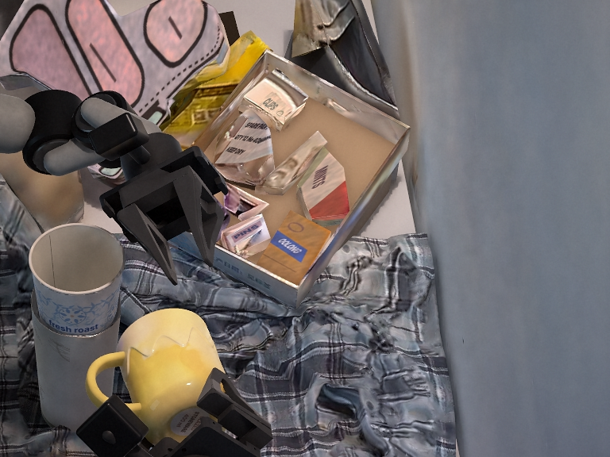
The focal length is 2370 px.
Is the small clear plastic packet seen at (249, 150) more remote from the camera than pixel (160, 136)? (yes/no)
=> Yes.
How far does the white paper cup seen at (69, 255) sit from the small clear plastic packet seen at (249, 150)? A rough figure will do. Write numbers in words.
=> Thirty-three centimetres.
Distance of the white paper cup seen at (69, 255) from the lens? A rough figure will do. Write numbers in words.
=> Two hundred twenty-three centimetres.
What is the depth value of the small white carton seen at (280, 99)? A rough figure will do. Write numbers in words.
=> Two hundred fifty-three centimetres.
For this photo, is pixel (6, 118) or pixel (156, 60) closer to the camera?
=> Pixel (6, 118).
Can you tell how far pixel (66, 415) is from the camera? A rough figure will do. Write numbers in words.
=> Two hundred thirty centimetres.
